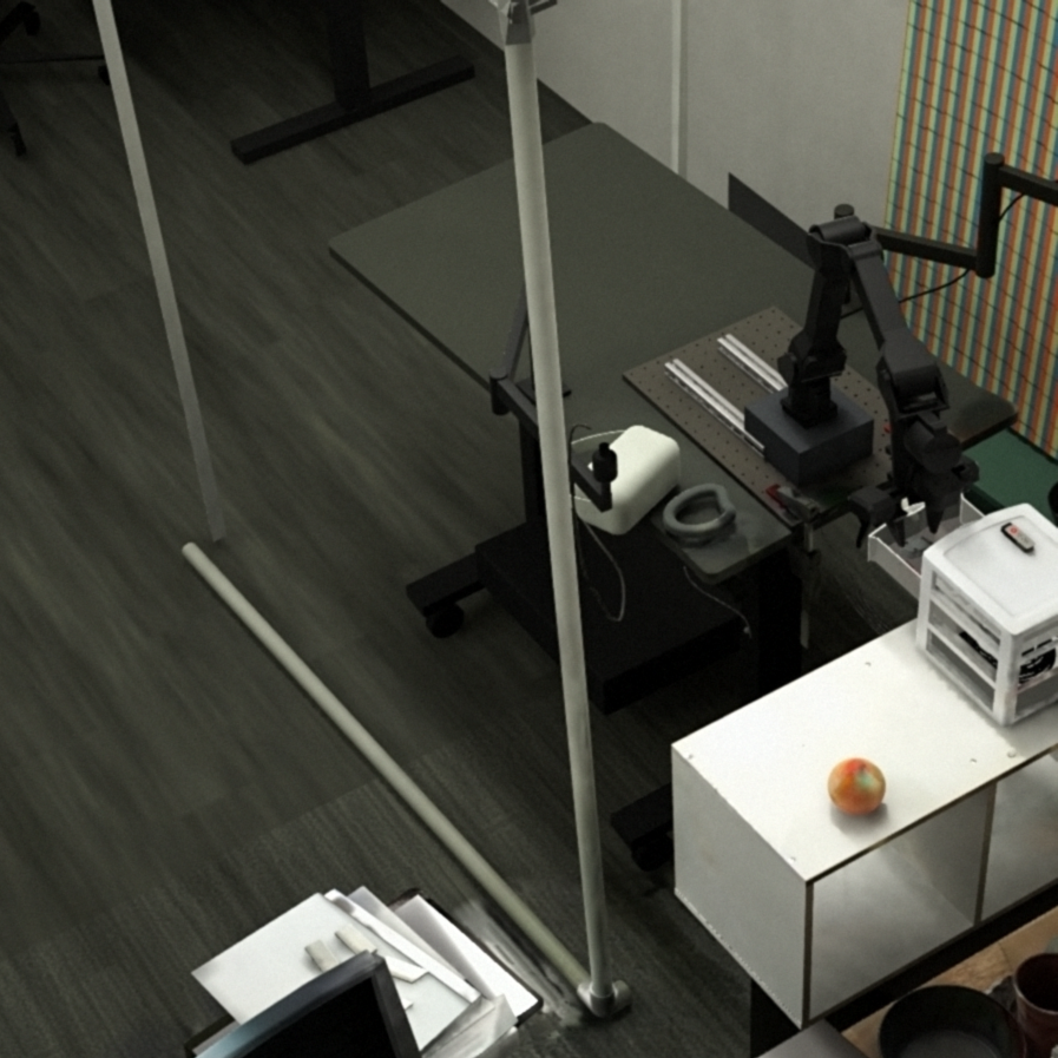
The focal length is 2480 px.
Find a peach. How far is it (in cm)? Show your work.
Pixel: (853, 775)
Endpoints: (826, 785), (885, 785)
Size in pixels = 885 - 826 = 59 px
Physical size ~ 7.5 cm
Distance from the camera = focal length * physical size / size in pixels = 2480 * 7.5 / 59 = 315.3 cm
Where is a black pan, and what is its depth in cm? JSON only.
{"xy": [957, 1032], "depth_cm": 304.1}
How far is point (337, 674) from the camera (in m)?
4.673
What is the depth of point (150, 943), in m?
4.235
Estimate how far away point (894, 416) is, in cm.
330.1
